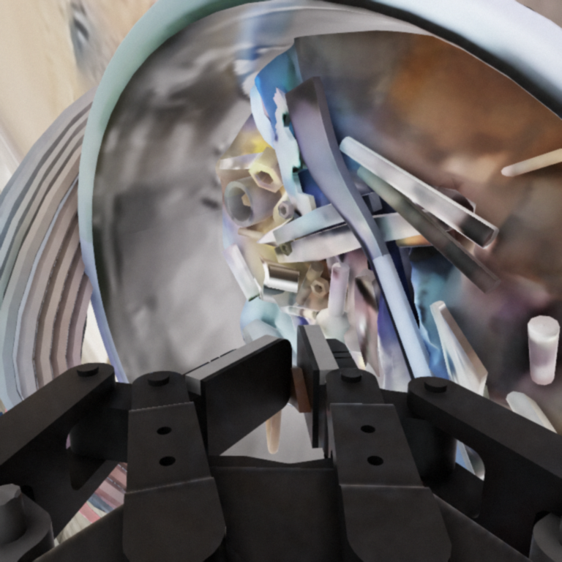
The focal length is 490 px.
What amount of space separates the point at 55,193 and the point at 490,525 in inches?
11.10

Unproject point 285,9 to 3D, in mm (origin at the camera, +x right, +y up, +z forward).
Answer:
(2, 88, 159)

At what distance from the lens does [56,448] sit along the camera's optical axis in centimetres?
9.8

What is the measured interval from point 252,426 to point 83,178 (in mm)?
188

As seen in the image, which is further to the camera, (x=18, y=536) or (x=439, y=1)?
(x=439, y=1)

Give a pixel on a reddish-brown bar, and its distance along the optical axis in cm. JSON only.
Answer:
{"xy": [296, 385], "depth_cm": 13.5}

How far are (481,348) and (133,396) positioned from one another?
0.132 metres

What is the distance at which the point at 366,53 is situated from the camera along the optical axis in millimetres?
190

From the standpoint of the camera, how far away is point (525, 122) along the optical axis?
6.52 inches

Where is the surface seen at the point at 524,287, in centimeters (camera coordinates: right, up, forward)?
(8.1, -0.2, 16.3)

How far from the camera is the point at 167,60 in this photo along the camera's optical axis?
0.665ft

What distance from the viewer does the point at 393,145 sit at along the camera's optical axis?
0.183 meters

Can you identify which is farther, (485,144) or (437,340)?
(437,340)

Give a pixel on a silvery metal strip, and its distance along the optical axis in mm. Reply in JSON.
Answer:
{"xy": [315, 251], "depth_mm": 260}

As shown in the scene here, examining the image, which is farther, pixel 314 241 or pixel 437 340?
pixel 314 241

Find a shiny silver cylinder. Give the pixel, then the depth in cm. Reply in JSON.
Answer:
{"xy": [285, 276], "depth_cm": 30.1}

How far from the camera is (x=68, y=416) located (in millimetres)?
101

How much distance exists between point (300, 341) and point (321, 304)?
0.149 m

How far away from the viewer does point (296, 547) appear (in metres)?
0.067

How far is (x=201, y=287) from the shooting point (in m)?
0.357

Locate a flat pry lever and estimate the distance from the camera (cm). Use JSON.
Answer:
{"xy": [328, 156], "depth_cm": 19.5}
